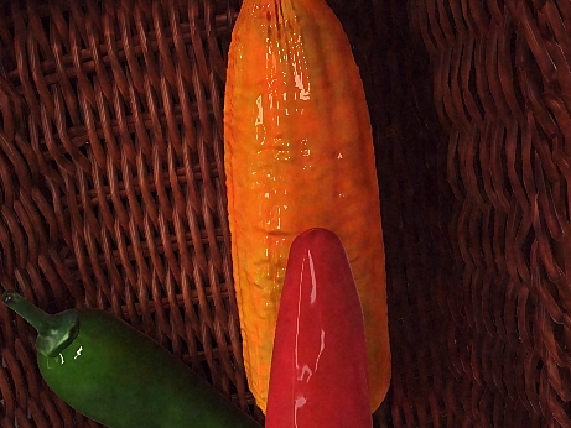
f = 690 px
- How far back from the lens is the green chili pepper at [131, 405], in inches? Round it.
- Roughly 9 inches.
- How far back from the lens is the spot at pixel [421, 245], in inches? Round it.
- Roughly 9 inches.
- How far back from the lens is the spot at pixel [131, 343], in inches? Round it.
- Roughly 9 inches.
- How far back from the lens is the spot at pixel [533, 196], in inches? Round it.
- Roughly 7 inches.
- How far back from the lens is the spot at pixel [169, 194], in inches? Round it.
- Roughly 10 inches.
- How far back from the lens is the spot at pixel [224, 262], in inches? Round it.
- Roughly 9 inches.
